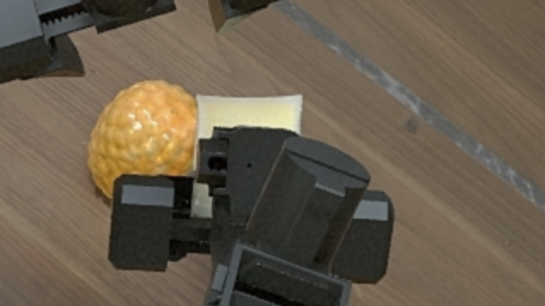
**What's the camera depth reading for the surface at (226, 69)?**
1.63 m

**How far away from the viewer does the surface at (472, 216) sit?**
1.64 m

**Of the surface at (35, 62) and the surface at (530, 86), is the latter farther from the camera? Write 1 for yes and 0 for no.**
1

**So how far away from us is the surface at (332, 77) in this picture?**
1.67 m

**Please tell me the depth of the surface at (458, 89) as seen from the camera.**
1.71 m

**Estimate how far from the lens the surface at (64, 142) is.**
1.52 m

**what's the real distance the surface at (530, 86) to the surface at (226, 69)**
0.30 m

